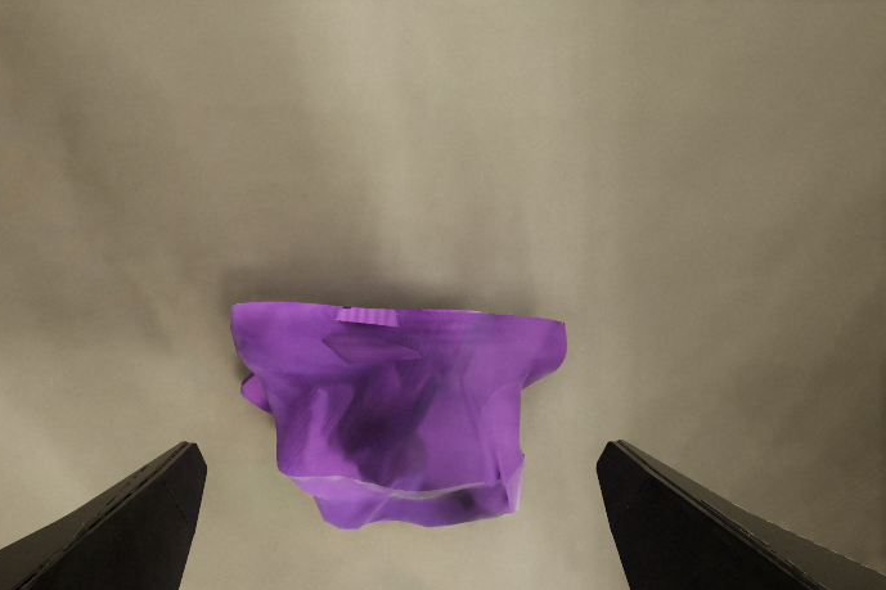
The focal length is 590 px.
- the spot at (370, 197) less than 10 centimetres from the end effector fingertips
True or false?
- true
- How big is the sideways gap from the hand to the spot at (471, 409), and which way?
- 1.5 centimetres right
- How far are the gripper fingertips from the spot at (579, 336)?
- ~5.5 centimetres
